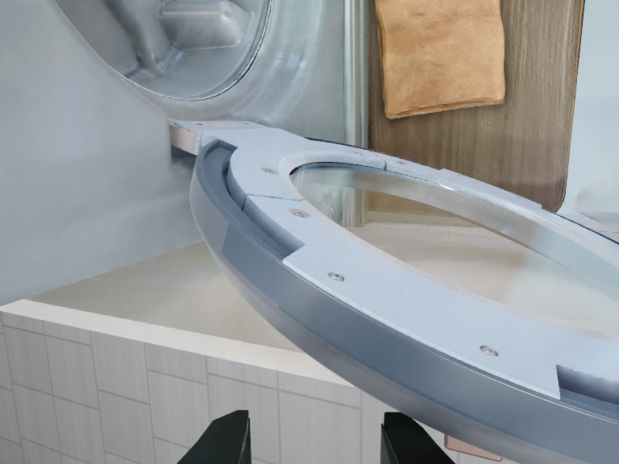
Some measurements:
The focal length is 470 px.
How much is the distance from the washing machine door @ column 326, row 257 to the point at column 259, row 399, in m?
1.669 metres

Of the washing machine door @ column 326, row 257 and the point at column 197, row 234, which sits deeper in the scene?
the point at column 197, row 234

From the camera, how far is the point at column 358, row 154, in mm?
285 millimetres

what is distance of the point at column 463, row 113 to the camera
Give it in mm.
402 millimetres

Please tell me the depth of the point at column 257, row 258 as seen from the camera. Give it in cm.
12.4 centimetres

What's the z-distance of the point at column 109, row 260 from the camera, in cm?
18.7 centimetres

